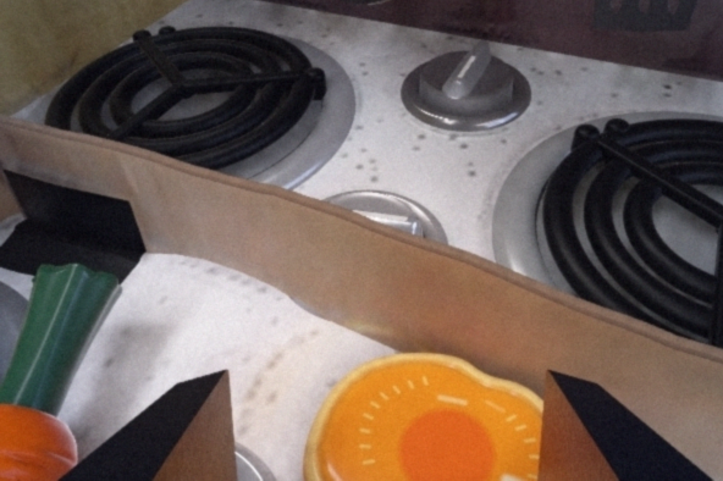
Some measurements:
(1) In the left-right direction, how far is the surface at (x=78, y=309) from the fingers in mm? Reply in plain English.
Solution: Best guess: 74mm left.
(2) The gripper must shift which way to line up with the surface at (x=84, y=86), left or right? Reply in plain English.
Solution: Left for the surface at (x=84, y=86).
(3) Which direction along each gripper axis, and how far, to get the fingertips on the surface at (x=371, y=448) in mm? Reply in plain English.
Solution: Approximately 3mm left, 15mm down and 17mm forward.
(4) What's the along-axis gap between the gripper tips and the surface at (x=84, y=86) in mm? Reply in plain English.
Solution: Looks like 158mm.
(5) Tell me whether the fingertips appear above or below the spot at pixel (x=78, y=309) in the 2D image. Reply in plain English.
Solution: In the 2D image, the fingertips are below the spot at pixel (x=78, y=309).
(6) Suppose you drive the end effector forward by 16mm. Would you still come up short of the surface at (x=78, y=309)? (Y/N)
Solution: Y
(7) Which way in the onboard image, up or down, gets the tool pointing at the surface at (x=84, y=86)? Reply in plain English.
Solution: Up, toward the surface at (x=84, y=86).
